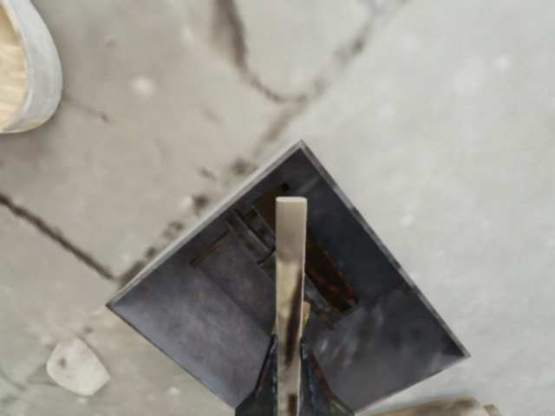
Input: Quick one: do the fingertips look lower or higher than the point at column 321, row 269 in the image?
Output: lower
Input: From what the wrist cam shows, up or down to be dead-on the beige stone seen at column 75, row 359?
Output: down
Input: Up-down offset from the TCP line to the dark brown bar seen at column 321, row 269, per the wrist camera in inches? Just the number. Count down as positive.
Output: -0.2
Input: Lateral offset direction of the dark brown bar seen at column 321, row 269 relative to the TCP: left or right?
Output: right
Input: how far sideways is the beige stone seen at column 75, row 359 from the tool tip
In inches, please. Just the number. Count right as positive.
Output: -6.3
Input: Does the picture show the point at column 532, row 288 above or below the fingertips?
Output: above
